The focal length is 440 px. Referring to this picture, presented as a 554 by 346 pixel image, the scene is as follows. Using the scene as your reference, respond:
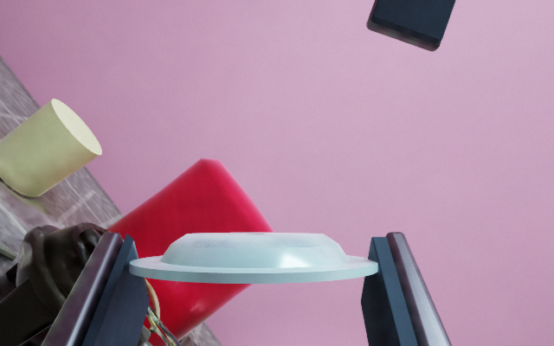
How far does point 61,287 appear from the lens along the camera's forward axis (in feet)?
0.995

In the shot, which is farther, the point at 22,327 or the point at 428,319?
the point at 22,327

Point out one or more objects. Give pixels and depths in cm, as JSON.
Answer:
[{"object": "pale round disc", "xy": [185, 255], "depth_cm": 8.0}, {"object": "pale yellow cylinder", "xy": [56, 131], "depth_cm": 44.8}]

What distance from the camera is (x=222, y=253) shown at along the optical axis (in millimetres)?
77

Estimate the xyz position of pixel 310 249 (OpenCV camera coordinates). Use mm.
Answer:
(6, 14, 80)

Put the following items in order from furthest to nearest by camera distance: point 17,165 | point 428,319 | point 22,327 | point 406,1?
point 17,165, point 22,327, point 406,1, point 428,319

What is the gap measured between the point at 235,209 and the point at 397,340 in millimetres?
392

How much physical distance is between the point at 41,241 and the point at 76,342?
0.285m

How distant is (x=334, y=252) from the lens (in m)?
0.084

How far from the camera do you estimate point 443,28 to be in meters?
0.131

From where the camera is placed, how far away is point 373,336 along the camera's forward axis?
3.56 inches

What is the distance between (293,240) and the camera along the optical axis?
3.16 inches

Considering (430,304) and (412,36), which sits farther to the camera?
(412,36)

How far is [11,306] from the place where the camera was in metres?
0.299

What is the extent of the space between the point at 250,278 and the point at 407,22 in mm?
97

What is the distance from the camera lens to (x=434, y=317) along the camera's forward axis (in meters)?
0.075

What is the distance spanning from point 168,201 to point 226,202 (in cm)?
6.9

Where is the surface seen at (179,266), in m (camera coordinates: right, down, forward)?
(-0.017, 0.016, 0.077)
